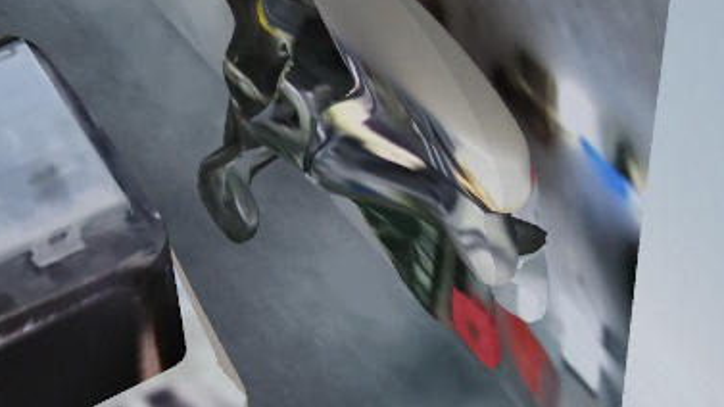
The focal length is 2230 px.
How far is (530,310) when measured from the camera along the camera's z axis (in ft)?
3.800

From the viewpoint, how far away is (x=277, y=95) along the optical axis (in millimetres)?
1117

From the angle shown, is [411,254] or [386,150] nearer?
[386,150]

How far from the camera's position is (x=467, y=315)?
4.007ft

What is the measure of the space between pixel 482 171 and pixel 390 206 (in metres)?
0.253

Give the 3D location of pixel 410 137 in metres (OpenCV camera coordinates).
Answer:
(0.019, -0.027, 0.904)

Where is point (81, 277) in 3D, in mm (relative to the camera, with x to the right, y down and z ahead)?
(-141, 37, 1126)

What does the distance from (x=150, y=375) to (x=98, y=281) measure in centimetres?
9.4

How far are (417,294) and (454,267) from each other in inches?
1.76

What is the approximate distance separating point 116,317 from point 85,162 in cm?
8.2

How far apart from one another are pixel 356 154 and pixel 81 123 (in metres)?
0.325

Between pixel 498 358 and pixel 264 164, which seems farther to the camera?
pixel 264 164

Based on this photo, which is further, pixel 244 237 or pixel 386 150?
pixel 244 237

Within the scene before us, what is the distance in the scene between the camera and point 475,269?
3.044ft

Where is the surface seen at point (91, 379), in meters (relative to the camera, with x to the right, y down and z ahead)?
(-0.143, 0.093, 1.177)

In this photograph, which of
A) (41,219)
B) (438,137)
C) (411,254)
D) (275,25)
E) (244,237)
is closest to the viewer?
(438,137)

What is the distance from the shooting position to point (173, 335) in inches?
46.87

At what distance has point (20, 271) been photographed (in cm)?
112.8

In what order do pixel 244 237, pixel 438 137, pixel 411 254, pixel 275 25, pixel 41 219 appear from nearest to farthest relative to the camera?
1. pixel 438 137
2. pixel 275 25
3. pixel 41 219
4. pixel 411 254
5. pixel 244 237

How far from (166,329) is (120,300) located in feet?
0.147

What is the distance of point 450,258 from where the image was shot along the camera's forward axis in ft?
3.927

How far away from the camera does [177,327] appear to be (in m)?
1.189

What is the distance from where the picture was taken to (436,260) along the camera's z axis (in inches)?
47.40
